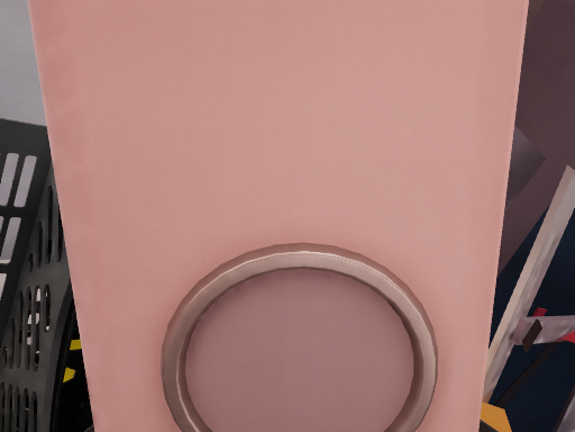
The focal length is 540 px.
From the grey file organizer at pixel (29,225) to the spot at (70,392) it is 8 in.
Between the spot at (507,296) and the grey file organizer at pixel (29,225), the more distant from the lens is the spot at (507,296).
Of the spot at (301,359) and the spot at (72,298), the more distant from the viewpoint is the spot at (72,298).
